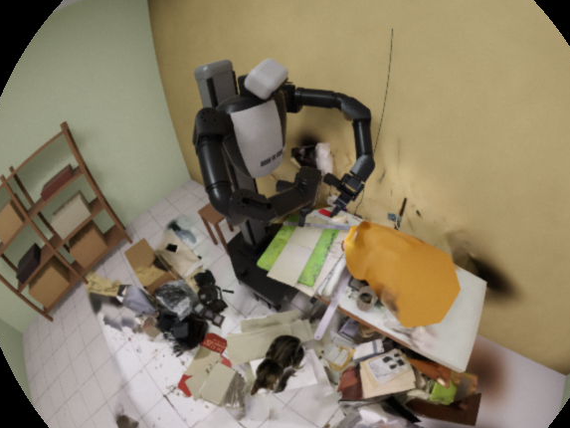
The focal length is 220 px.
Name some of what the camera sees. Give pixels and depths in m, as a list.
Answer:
- orange-yellow bag (412, 264): 0.649 m
- green cutting board (328, 238): 1.008 m
- tabby cat (269, 372): 0.872 m

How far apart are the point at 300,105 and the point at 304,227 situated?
57.4 centimetres

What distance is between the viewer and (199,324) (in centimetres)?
137.4

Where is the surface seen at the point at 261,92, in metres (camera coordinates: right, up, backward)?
(-0.081, 0.393, -0.645)

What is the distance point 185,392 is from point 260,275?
1.032m

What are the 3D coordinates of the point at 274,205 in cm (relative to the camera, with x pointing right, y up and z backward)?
(-3.3, 2.5, -66.6)

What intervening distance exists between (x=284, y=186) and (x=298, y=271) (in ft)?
1.146

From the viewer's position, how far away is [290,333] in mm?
1170

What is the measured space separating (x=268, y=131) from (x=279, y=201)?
0.296 metres

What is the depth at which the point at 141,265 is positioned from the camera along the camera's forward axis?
4.998 feet

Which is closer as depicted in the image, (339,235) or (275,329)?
(339,235)

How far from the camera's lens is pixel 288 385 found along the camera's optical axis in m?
0.925

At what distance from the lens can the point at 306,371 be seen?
97.8 cm

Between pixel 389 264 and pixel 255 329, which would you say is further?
pixel 255 329

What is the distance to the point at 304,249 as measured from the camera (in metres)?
0.973

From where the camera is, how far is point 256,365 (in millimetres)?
1025

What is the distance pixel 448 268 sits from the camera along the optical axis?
2.090ft

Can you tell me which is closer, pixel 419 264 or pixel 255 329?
pixel 419 264
